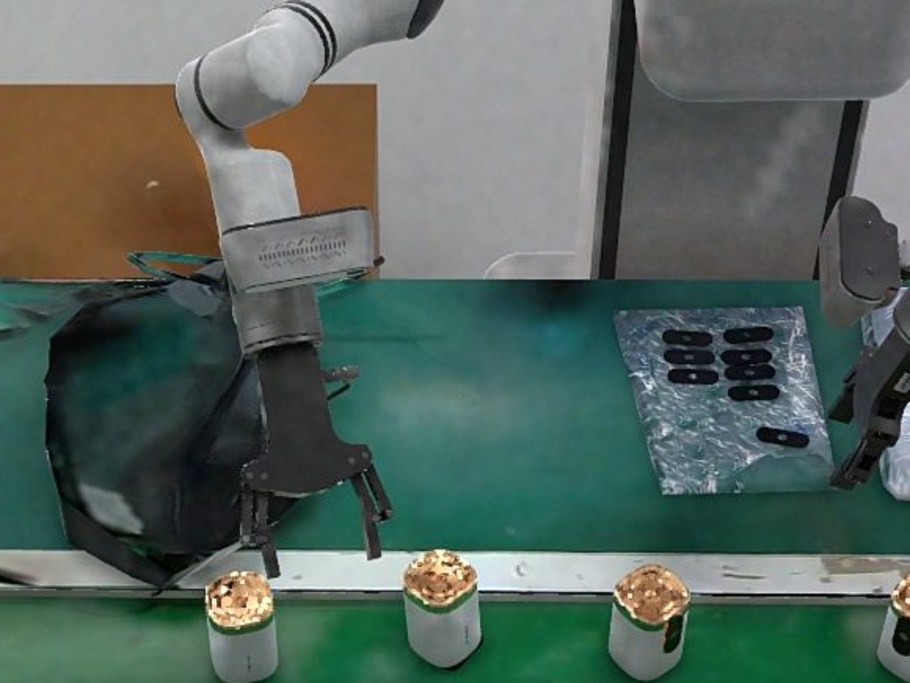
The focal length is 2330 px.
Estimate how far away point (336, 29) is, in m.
1.641
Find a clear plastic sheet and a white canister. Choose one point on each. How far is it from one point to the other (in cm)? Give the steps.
Clear plastic sheet: at (698, 456), depth ≈ 186.9 cm
White canister: at (444, 592), depth ≈ 171.2 cm
Gap in the image plane ≈ 23.6 cm
Depth gap = 186.9 - 171.2 = 15.7 cm
Distance = √(gap in the image plane² + depth gap²) = √(23.6² + 15.7²) = 28.3 cm
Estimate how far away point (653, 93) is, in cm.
195.1
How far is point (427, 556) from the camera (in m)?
1.735
